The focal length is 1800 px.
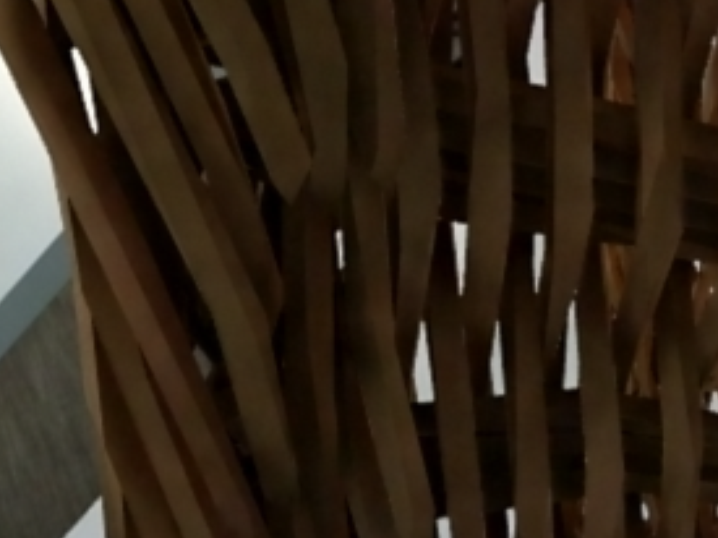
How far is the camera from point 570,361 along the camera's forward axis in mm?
657

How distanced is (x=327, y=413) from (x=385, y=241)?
13 mm

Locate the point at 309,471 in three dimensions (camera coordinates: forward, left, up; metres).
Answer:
(0.115, 0.003, -0.013)

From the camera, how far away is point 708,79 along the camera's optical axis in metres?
0.27

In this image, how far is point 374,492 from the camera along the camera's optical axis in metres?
0.12

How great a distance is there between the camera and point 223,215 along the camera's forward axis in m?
0.10

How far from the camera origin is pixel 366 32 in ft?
0.32

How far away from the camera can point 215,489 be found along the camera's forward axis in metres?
0.11

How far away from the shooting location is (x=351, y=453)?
0.11m

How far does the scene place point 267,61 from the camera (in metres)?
0.09

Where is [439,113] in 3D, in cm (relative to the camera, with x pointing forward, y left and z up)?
(10.7, -0.5, 0.9)

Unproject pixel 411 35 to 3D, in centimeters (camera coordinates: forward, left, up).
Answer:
(10.0, -0.3, 1.3)

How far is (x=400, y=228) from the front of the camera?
106mm
